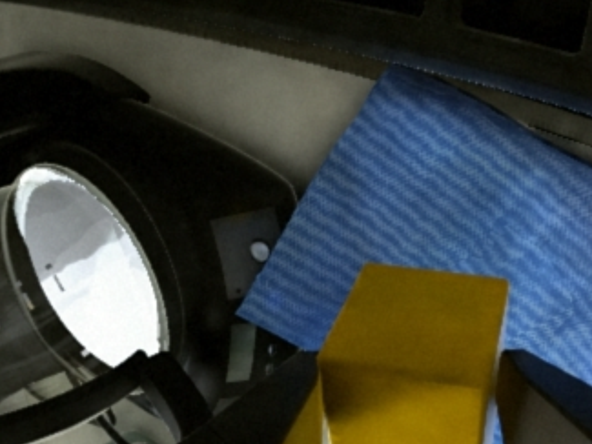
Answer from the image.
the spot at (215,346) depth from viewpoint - 28.2 centimetres.
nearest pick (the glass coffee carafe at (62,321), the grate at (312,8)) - The grate.
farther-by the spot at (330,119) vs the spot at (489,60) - 8.2 centimetres.
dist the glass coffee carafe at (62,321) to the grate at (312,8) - 16.1 centimetres.
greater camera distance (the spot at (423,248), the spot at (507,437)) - The spot at (423,248).
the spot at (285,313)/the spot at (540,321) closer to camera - The spot at (540,321).
